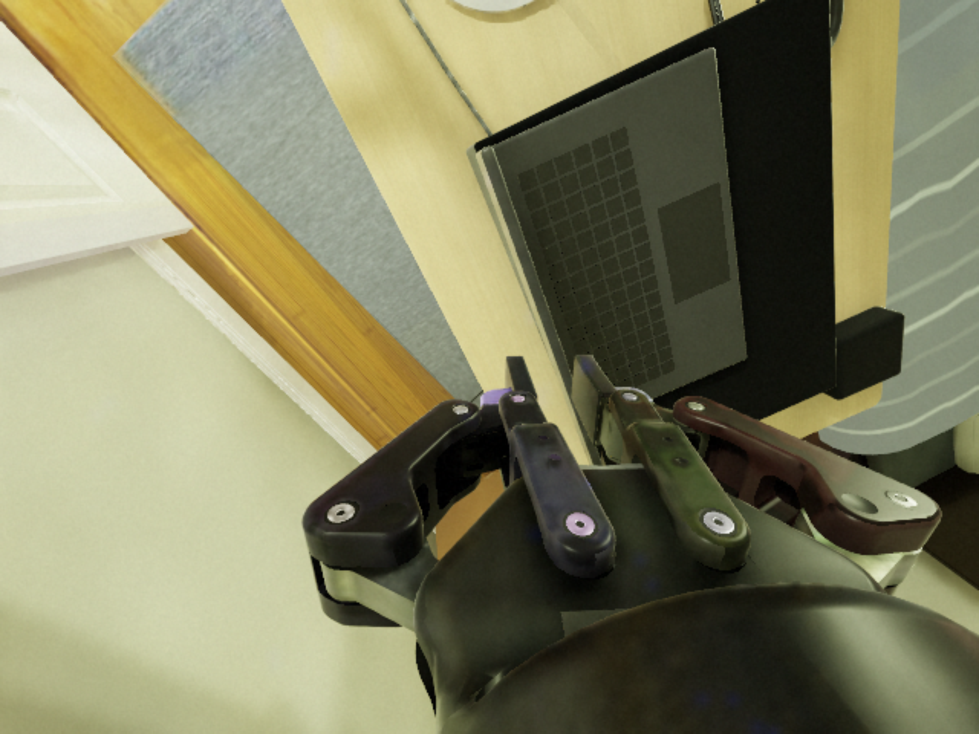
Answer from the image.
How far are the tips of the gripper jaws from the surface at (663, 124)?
Approx. 340 millimeters
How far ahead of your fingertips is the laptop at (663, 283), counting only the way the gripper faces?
Approx. 283 millimeters
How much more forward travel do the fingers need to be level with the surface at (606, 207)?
Approx. 272 millimeters
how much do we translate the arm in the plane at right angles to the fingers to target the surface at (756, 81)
Right 247 millimeters; up 172 millimeters
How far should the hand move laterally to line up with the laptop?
Right 181 millimeters
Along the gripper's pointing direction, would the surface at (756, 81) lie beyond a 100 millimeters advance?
Yes
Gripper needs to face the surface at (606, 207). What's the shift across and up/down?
Right 104 millimeters; up 60 millimeters
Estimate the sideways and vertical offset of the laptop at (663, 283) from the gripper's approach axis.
Right 181 millimeters; down 19 millimeters
